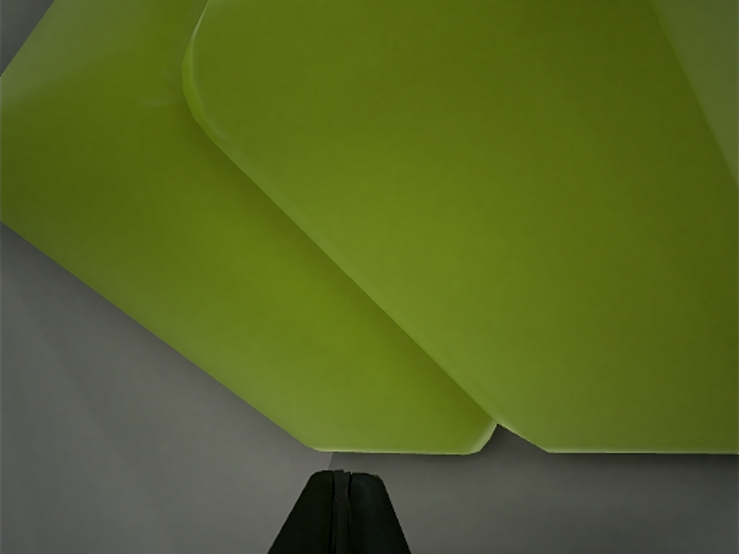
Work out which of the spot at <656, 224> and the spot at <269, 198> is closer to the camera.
The spot at <656, 224>.
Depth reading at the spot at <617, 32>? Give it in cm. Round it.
About 10 centimetres.
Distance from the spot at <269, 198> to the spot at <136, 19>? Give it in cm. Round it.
About 4 centimetres.
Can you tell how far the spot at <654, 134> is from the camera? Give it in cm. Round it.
About 11 centimetres.
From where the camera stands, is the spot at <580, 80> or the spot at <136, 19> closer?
The spot at <580, 80>.
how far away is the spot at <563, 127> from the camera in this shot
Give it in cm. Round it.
About 10 centimetres.
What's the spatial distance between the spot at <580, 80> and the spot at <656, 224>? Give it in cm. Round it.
About 3 centimetres.
